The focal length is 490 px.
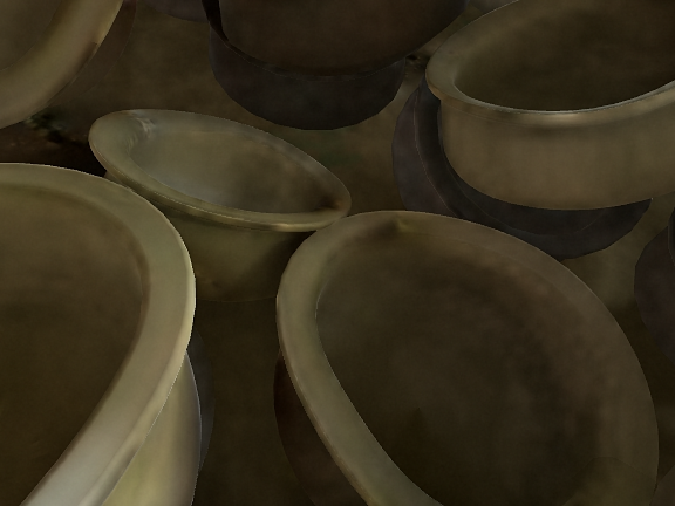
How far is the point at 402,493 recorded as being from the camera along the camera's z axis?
0.142 metres

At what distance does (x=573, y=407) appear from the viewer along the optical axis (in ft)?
0.647

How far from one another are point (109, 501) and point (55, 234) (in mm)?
93

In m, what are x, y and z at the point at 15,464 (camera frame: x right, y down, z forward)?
(-0.094, 0.062, 0.141)

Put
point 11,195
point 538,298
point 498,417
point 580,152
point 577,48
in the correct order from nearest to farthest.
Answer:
point 11,195, point 580,152, point 538,298, point 498,417, point 577,48

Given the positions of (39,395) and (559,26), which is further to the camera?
(559,26)

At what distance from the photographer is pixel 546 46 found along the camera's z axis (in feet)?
0.801

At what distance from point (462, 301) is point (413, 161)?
75mm

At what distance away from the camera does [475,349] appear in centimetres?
23.4

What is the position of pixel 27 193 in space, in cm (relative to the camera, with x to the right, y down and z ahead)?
(-9.3, -1.8, 14.5)

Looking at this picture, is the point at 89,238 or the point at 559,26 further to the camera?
the point at 559,26

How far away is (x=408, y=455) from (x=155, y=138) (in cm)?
18.7

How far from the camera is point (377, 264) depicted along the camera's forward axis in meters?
0.214

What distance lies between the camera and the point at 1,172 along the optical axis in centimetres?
14.7

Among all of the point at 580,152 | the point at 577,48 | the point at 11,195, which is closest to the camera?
the point at 11,195

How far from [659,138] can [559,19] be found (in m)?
0.101

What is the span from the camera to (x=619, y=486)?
15.0 centimetres

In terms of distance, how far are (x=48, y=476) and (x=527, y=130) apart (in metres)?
0.170

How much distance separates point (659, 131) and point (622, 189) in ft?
0.069

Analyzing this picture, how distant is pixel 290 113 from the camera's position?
289mm

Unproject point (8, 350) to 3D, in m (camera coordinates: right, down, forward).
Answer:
(-0.112, 0.033, 0.165)

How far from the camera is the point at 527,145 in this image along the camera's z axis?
17.7 centimetres
